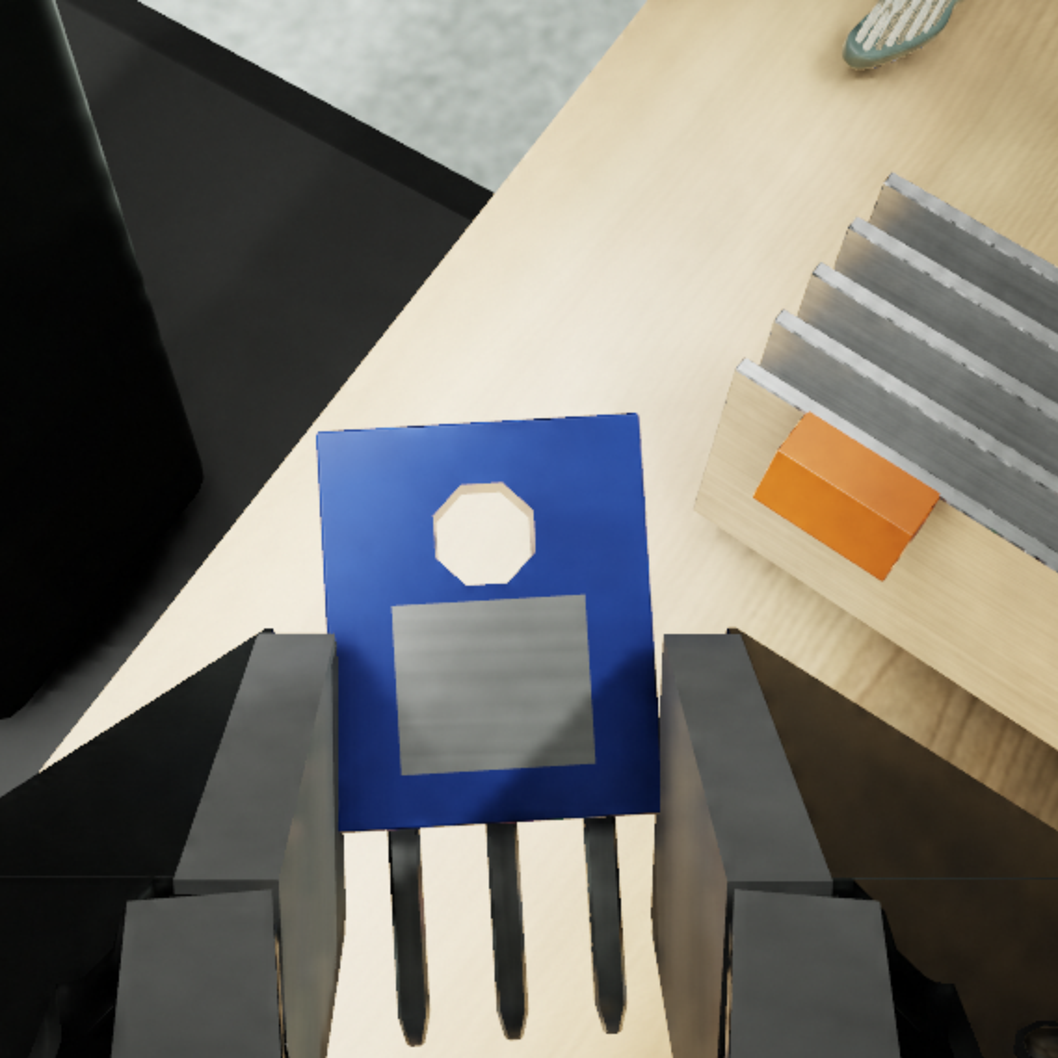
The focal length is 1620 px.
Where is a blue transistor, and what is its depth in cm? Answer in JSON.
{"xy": [517, 698], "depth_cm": 12.9}
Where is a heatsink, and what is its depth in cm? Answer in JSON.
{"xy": [906, 491], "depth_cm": 24.5}
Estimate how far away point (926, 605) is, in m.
0.271
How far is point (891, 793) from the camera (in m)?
0.103
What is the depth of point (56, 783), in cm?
10.4
